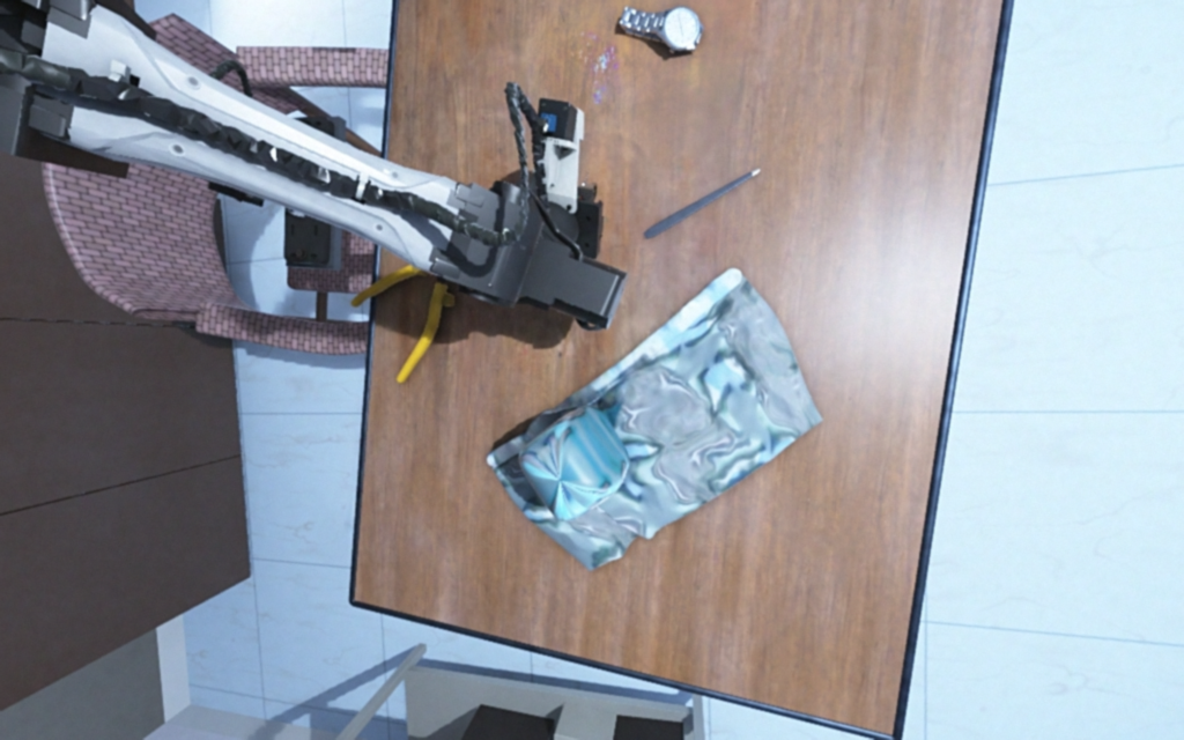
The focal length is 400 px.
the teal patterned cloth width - 20.0cm
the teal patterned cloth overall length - 38.5cm
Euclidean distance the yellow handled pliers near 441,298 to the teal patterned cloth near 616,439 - 30.0cm
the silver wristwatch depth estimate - 45.4cm
